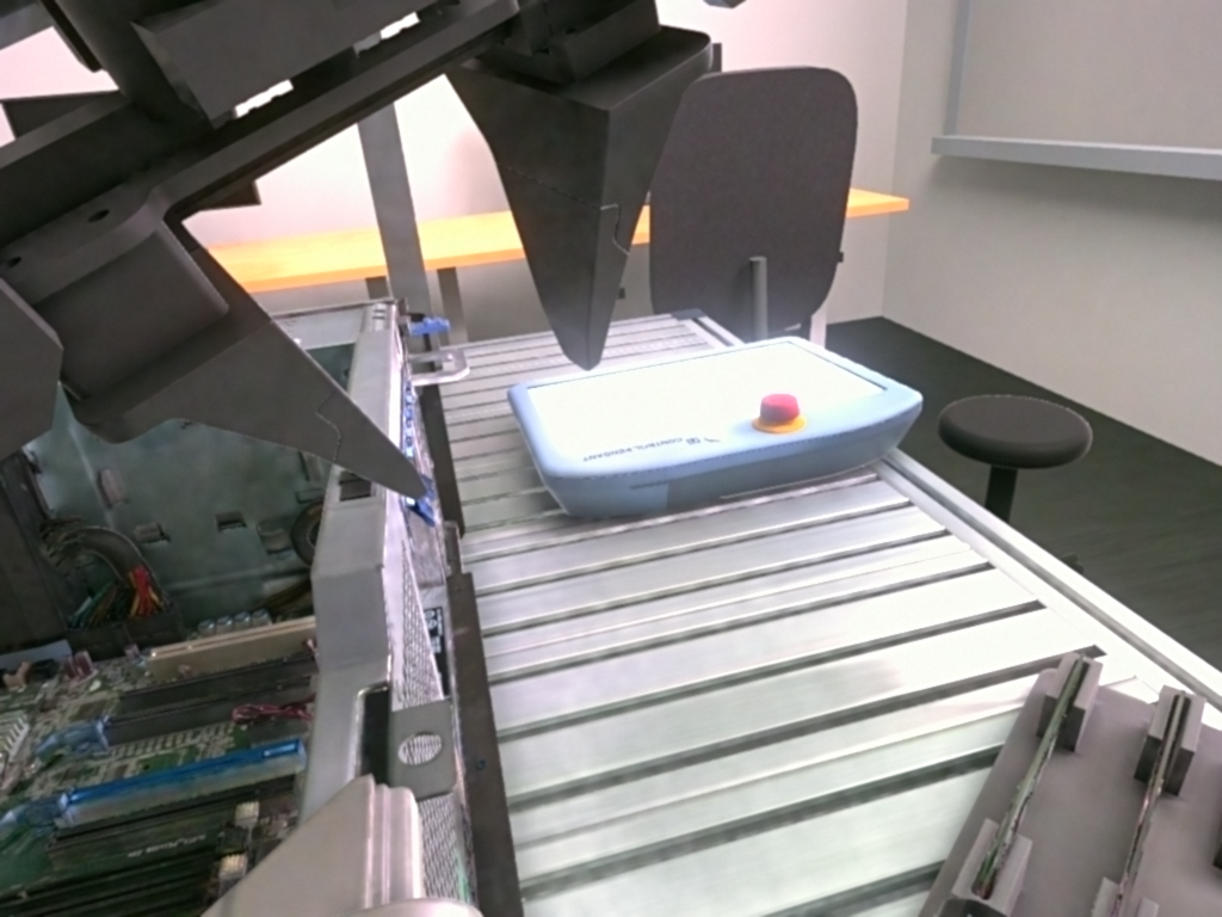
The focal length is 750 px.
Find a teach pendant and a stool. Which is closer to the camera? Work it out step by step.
Teach pendant: pixel (851, 417), depth: about 53.6 cm
Stool: pixel (1022, 442), depth: about 132.2 cm
Compare the depths: 53.6 < 132.2
Closer: teach pendant
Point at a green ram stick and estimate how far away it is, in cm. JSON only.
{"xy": [1165, 749], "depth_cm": 27.9}
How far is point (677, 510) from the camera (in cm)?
53.5
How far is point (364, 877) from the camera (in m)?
0.113
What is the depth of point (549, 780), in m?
0.334
